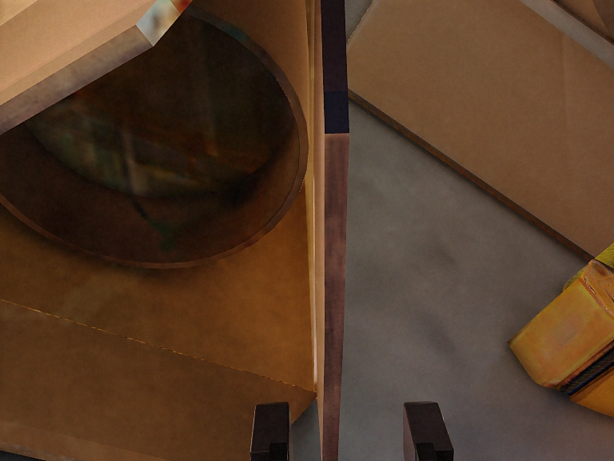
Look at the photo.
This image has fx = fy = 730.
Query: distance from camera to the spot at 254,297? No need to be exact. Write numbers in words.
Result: thirty-two centimetres
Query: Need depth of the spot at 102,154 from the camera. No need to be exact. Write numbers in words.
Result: thirty centimetres
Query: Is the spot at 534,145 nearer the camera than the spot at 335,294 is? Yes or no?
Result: no
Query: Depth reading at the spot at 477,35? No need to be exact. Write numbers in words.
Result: seventy-three centimetres
